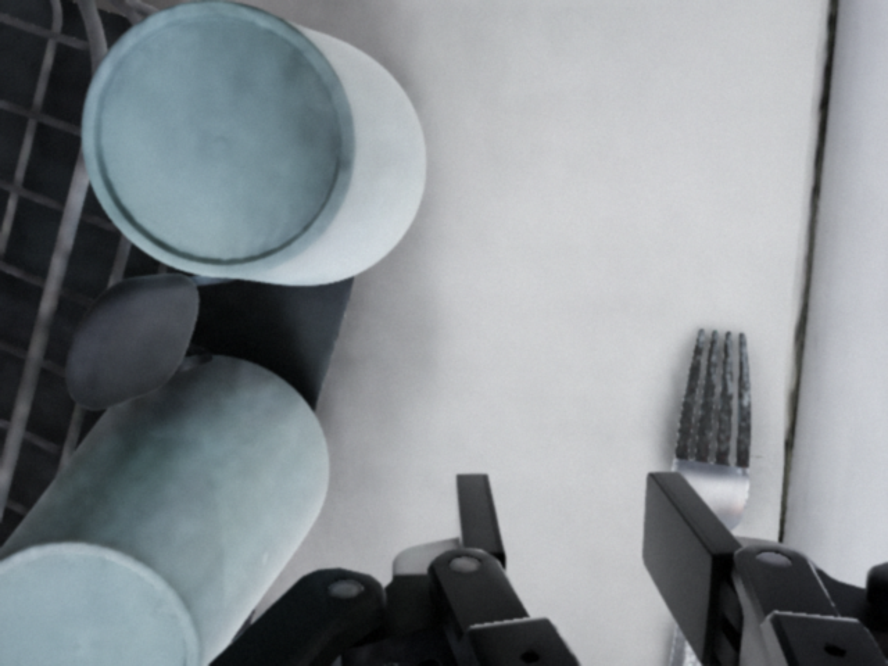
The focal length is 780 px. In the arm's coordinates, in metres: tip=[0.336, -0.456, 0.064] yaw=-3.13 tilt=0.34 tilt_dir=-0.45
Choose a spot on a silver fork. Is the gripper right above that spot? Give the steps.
Silver fork: pixel (727, 489)
Going straight down, the gripper lands at: (606, 414)
Offset right in the image ≈ 0.043 m
Offset up in the image ≈ -0.021 m
Image right, in the arm's axes = (cos(yaw), sin(yaw)) = (cos(-3.13), sin(-3.13)) = (-1.000, -0.012)
Image up, in the arm's axes = (-sin(yaw), cos(yaw)) = (0.012, -1.000)
Move = offset right × image right + offset up × image up = 0.043 × (-1.000, -0.012) + (-0.021) × (0.012, -1.000) = (-0.043, 0.020) m
Goal = tip + move = (0.336, -0.456) + (-0.043, 0.020) = (0.293, -0.436) m
Length of the move = √((-0.043)² + 0.020²) = 0.047 m
Lined up (within 0.02 m)? 0.047 ≥ 0.02, so no
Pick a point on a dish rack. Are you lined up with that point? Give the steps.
Dish rack: pixel (158, 308)
Going straight down, the gripper lands at: (606, 414)
Offset right in the image ≈ -0.118 m
Offset up in the image ≈ 0.043 m
Image right, in the arm's axes = (cos(yaw), sin(yaw)) = (cos(-3.13), sin(-3.13)) = (-1.000, -0.012)
Image up, in the arm's axes = (-sin(yaw), cos(yaw)) = (0.012, -1.000)
Move = offset right × image right + offset up × image up = -0.118 × (-1.000, -0.012) + 0.043 × (0.012, -1.000) = (0.119, -0.042) m
Goal = tip + move = (0.336, -0.456) + (0.119, -0.042) = (0.455, -0.498) m
Length of the move = √(0.119² + (-0.042)²) = 0.126 m
Lined up (within 0.02 m)? 0.126 ≥ 0.02, so no
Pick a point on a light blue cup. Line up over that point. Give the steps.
Light blue cup: pixel (225, 168)
Going straight down, the gripper lands at: (606, 414)
Offset right in the image ≈ -0.067 m
Offset up in the image ≈ 0.074 m
Image right, in the arm's axes = (cos(yaw), sin(yaw)) = (cos(-3.13), sin(-3.13)) = (-1.000, -0.012)
Image up, in the arm's axes = (-sin(yaw), cos(yaw)) = (0.012, -1.000)
Move = offset right × image right + offset up × image up = -0.067 × (-1.000, -0.012) + 0.074 × (0.012, -1.000) = (0.068, -0.073) m
Goal = tip + move = (0.336, -0.456) + (0.068, -0.073) = (0.404, -0.529) m
Length of the move = √(0.068² + (-0.073)²) = 0.100 m
Lined up already (within 0.02 m)? 0.100 ≥ 0.02, so no
